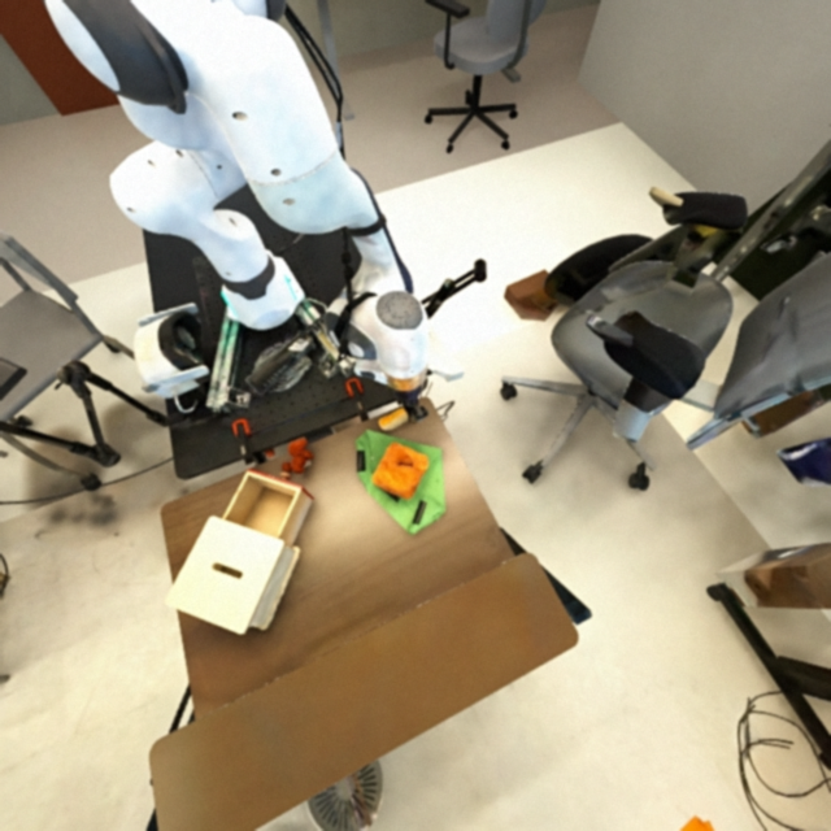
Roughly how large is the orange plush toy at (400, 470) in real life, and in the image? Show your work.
Physical size ≈ 10.2 cm
Edges: (389, 493), (411, 449)
Size in the image = √((411 − 389)² + (493 − 449)²) = 49 px
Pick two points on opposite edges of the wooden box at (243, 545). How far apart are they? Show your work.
Physical size ≈ 18.0 cm
Edges: (203, 529), (294, 567)
Size in the image = √((294 − 203)² + (567 − 529)²) = 99 px
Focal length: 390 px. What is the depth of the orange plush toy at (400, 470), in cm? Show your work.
Depth = focal length × physical size ÷ size in the image = 390 × 10.2 ÷ 49 = 81.2 cm
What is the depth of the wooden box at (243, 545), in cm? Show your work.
Depth = focal length × physical size ÷ size in the image = 390 × 18.0 ÷ 99 = 70.9 cm
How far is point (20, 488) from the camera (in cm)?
158.4
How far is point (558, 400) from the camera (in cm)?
170.9
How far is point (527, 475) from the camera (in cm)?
151.4
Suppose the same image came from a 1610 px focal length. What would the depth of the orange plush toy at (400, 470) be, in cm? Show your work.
Depth = focal length × physical size ÷ size in the image = 1610 × 10.2 ÷ 49 = 335.1 cm
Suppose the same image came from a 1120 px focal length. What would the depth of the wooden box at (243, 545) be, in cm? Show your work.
Depth = focal length × physical size ÷ size in the image = 1120 × 18.0 ÷ 99 = 203.6 cm
